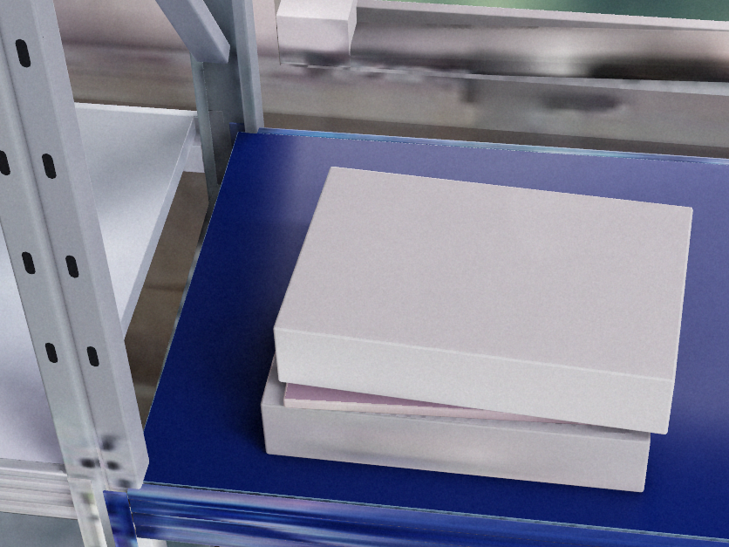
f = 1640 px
Given the spot at 603,127 and the white carton at 404,290, return the one farther from the camera.

spot at 603,127

At what distance from the camera does the spot at 275,544 appear in millimetres? Just the number.

1094

distance camera the spot at 303,362
Answer in millimetres. Just the number.

1045

What's the distance to the spot at 630,445 from the camera position in millimetres? Just the number.

1030

what is distance between the spot at 371,539 and the white carton at 404,290
Answer in millimetres. Just the number.

166

